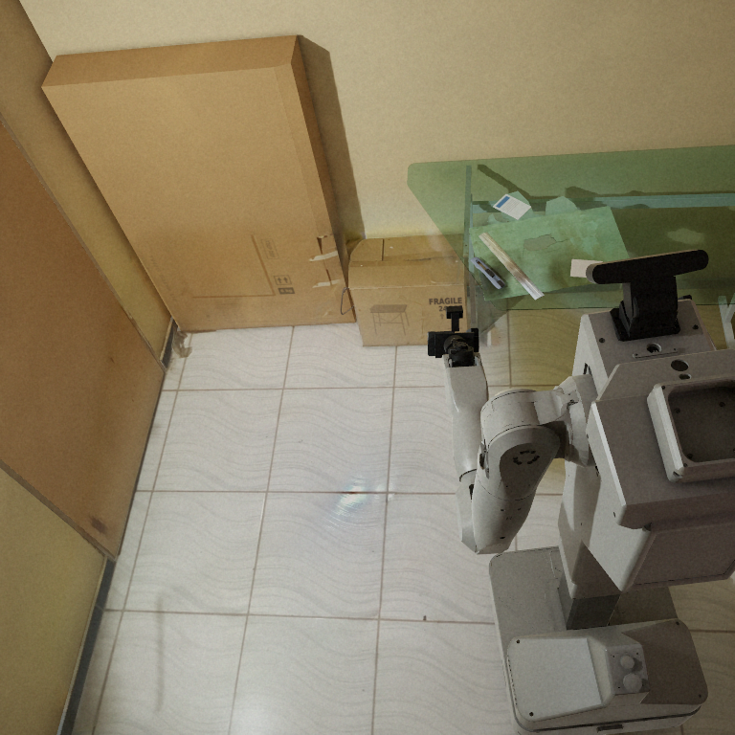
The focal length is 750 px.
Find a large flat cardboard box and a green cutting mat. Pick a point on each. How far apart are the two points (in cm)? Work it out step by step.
Large flat cardboard box: at (213, 216), depth ~ 266.6 cm
Green cutting mat: at (582, 227), depth ~ 231.5 cm
Difference across the image ~ 120.6 cm
Depth difference = 266.6 - 231.5 = 35.1 cm
Total distance = sqrt(difference across the image**2 + depth difference**2) = sqrt(120.6**2 + 35.1**2) = 125.6 cm
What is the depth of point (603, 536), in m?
1.322
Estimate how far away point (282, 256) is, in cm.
282.1
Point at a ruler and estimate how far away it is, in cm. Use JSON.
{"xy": [512, 266], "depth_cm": 226.3}
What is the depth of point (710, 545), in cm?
111.5
